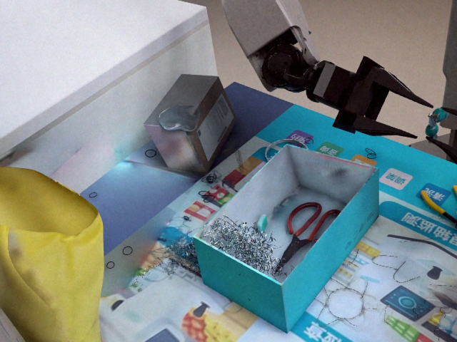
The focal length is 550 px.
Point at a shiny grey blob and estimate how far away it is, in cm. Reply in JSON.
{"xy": [177, 112], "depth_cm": 102.3}
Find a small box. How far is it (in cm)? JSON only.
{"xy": [217, 122], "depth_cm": 110.3}
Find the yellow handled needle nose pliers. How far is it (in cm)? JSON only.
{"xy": [440, 211], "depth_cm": 90.4}
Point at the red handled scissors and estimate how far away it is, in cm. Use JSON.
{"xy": [288, 252], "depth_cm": 87.2}
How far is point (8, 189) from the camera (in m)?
0.840
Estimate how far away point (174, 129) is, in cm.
99.2
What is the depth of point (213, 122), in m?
1.090
